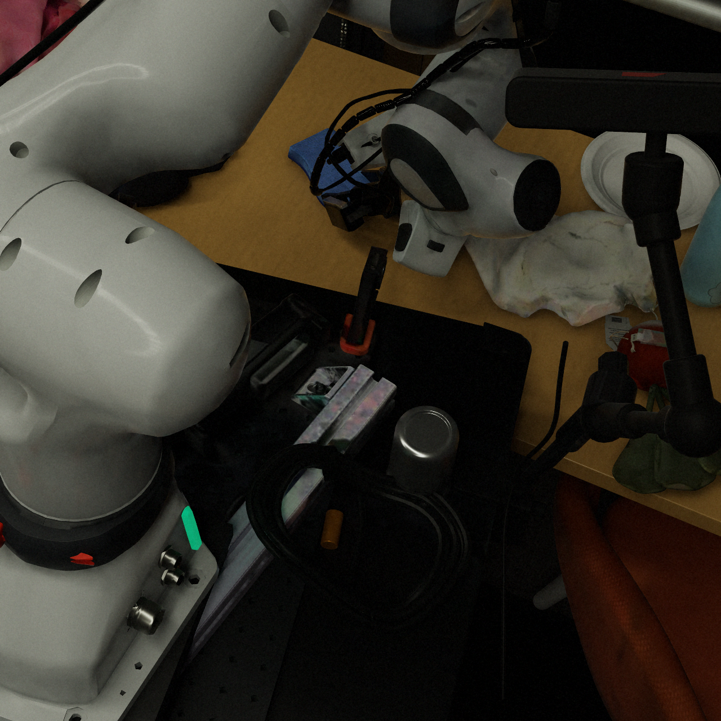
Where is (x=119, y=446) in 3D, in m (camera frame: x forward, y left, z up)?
(0.753, 0.146, -0.052)

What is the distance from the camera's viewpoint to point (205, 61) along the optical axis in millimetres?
665

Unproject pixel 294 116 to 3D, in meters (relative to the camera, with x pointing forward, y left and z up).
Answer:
(1.558, 0.083, 0.306)

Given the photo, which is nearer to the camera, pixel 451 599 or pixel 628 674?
pixel 451 599

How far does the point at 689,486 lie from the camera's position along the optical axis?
1.27m

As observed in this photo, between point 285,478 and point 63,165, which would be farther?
point 285,478

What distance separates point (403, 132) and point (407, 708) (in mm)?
523

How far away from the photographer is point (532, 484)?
1.06 m

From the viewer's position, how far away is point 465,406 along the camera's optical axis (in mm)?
1130

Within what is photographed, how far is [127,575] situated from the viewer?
2.797 ft

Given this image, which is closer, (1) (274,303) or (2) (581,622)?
(1) (274,303)

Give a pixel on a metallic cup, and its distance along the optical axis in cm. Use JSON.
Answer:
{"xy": [423, 457], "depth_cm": 100.4}

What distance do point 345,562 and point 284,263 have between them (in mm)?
483

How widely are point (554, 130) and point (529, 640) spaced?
0.84 metres

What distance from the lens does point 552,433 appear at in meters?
0.97

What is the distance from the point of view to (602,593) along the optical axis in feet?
4.32

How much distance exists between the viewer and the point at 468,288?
142.2cm

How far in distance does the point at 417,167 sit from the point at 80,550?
1.723 feet
